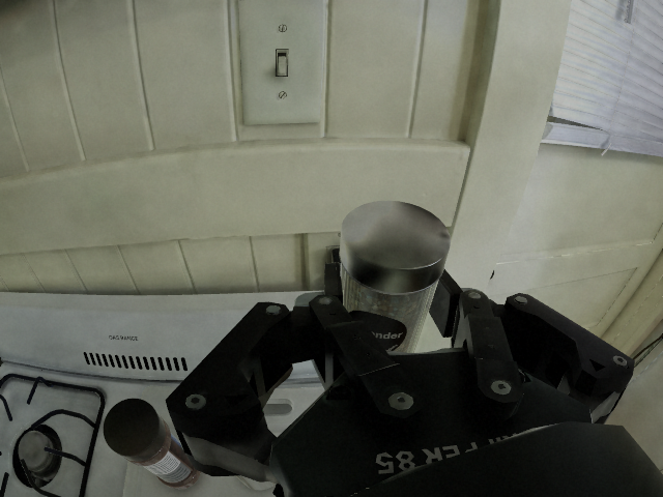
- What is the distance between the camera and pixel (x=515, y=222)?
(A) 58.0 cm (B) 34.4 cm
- A
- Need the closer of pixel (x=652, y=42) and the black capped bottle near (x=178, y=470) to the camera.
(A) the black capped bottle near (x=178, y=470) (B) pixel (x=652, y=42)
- A
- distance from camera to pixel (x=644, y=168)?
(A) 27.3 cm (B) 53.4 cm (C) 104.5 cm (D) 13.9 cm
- B
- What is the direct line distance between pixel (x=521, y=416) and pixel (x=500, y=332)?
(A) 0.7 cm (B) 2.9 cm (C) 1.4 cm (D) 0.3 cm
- B
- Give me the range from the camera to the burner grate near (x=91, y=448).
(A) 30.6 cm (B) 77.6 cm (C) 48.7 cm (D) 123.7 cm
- A
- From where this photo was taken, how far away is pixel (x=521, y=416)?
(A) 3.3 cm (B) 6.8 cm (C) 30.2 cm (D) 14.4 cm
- B
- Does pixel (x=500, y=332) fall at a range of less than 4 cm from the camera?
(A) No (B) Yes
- A
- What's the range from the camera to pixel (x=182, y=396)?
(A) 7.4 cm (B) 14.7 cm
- A
